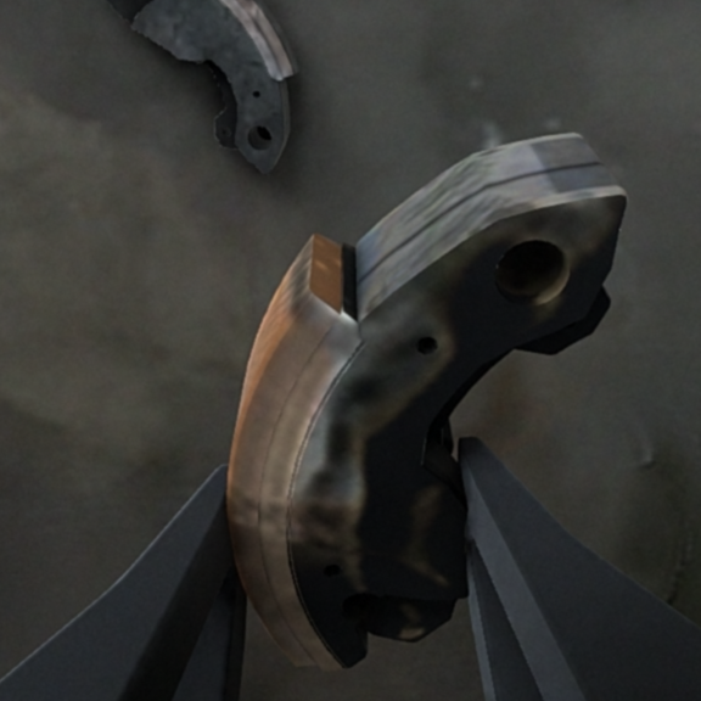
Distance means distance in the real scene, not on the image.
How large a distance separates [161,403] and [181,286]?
0.05 m

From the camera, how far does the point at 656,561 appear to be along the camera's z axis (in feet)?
1.17

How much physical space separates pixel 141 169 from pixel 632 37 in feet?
0.61

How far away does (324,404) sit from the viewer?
0.09 m

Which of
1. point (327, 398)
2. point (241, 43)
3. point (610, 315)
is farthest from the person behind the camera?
point (610, 315)

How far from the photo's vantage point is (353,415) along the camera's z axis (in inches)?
3.70

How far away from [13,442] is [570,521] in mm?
246

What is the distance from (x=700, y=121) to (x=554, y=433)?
14.1 centimetres

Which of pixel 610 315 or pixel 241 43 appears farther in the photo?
pixel 610 315

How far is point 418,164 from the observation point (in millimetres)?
284

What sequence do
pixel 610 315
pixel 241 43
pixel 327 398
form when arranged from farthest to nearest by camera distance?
pixel 610 315 → pixel 241 43 → pixel 327 398

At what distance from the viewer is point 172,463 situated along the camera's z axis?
0.34 m

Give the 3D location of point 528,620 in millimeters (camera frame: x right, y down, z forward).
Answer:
(17, 26, 76)

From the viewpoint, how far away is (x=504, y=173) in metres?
0.09

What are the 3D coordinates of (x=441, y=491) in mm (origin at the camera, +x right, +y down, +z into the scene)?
(12, 18, 101)

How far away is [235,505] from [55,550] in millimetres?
294

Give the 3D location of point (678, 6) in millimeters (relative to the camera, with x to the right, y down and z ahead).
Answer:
(116, -122, 256)

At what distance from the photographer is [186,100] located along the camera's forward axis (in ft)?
0.91

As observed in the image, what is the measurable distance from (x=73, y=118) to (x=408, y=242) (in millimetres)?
233

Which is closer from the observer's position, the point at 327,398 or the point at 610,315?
the point at 327,398

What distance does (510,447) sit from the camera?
13.18 inches

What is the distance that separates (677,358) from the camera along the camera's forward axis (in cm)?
31.4
